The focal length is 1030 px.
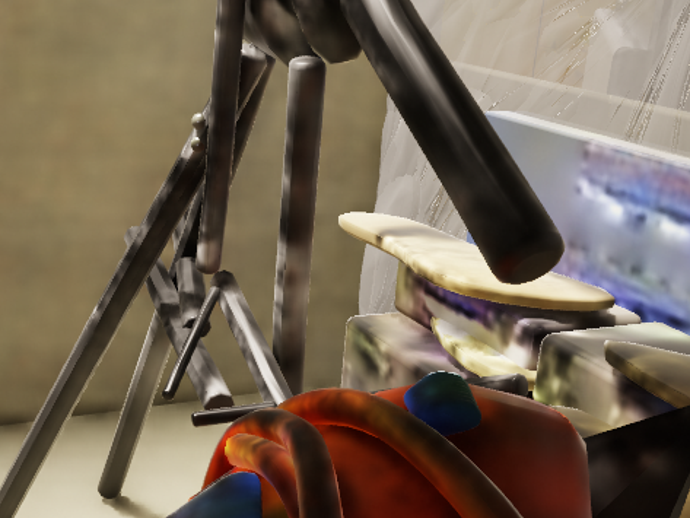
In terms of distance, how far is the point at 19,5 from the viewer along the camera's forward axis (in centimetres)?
41.3

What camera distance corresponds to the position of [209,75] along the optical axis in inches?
18.19

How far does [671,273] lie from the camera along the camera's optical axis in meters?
0.342

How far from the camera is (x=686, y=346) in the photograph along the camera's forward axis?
0.316 metres

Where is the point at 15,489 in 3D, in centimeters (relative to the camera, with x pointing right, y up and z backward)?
(-11.7, -8.2, -35.4)

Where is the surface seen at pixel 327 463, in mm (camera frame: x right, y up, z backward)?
(-3, -32, -160)

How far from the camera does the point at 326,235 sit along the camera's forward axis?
516mm

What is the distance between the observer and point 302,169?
0.903 ft

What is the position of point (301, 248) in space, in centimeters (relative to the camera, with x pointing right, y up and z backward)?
(-1.2, 0.3, -28.4)

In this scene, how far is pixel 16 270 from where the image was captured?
443mm

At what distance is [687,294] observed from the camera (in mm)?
337

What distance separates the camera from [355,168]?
513 mm
